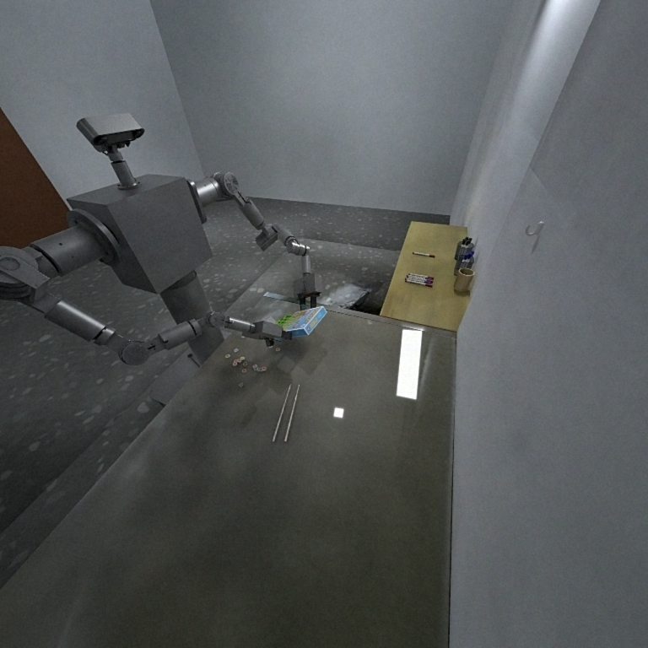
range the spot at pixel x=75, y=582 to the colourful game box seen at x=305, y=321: 922 millimetres
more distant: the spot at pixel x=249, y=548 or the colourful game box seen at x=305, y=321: The colourful game box seen at x=305, y=321
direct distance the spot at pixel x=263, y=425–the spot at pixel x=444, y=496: 576 millimetres
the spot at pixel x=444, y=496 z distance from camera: 716 millimetres
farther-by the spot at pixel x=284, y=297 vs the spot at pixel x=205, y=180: 385 millimetres
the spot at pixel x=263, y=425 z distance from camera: 885 millimetres
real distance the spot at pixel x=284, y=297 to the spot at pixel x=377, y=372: 664 millimetres
